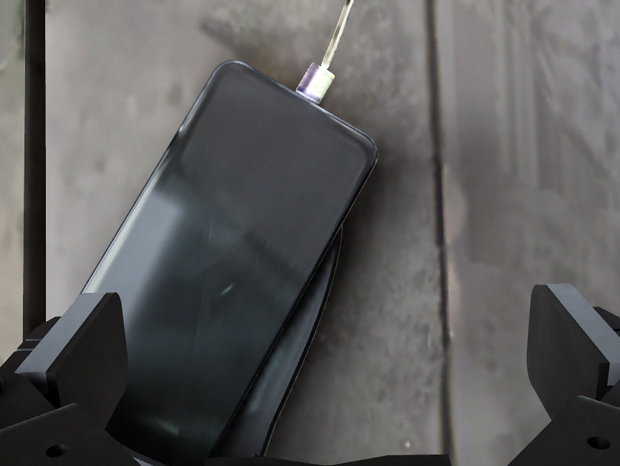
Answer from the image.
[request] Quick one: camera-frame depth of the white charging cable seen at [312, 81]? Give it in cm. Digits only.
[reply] 27.5
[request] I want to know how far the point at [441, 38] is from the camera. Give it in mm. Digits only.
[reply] 317
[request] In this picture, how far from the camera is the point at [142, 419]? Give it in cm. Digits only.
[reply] 25.8
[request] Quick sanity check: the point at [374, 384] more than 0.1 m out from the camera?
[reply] Yep
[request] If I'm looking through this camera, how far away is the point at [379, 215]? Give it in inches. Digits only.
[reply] 12.1
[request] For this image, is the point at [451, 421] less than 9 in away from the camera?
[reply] Nope
